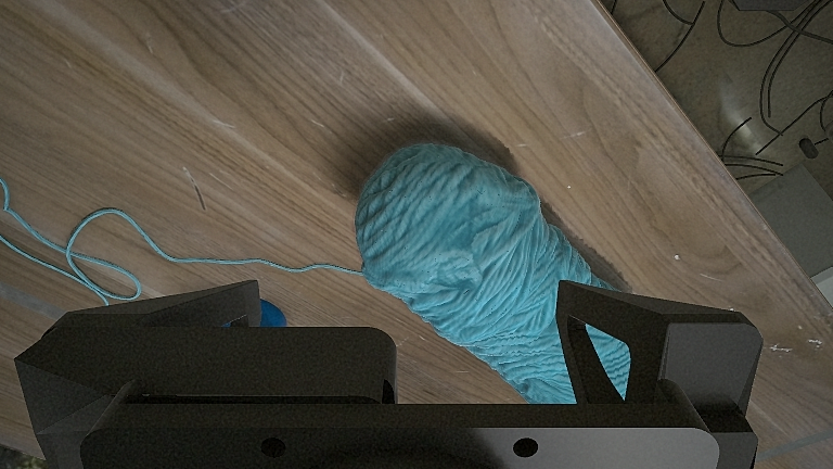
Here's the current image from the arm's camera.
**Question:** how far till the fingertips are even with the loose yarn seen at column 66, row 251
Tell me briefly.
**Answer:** 234 mm or so.

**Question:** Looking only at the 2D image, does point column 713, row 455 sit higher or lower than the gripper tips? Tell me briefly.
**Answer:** Point column 713, row 455 is lower in the 2D image.

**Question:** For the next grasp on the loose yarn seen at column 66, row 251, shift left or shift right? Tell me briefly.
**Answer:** Hmm, left.

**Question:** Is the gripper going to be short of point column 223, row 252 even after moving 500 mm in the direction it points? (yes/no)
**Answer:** no

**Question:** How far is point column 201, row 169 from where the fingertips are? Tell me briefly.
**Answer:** About 260 mm from point column 201, row 169.

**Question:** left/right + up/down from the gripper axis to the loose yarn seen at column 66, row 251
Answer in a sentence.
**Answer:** It's 261 mm to the left and 87 mm down in the gripper's frame.

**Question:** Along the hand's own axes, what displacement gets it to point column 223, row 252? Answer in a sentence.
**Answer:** The hand-frame displacement from the fingertips to point column 223, row 252 is 146 mm to the left, 92 mm down and 243 mm forward.

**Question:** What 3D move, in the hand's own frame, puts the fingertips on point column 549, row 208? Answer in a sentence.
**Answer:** In the end effector's own frame, reaching point column 549, row 208 takes a move of 99 mm to the right, 52 mm down and 230 mm forward.

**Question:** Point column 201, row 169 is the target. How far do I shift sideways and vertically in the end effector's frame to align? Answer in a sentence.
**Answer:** The sideways and vertical offset from the gripper's axis to point column 201, row 169 is 144 mm to the left and 19 mm down.

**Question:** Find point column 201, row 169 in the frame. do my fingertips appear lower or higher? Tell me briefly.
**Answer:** The fingertips are lower in the frame.

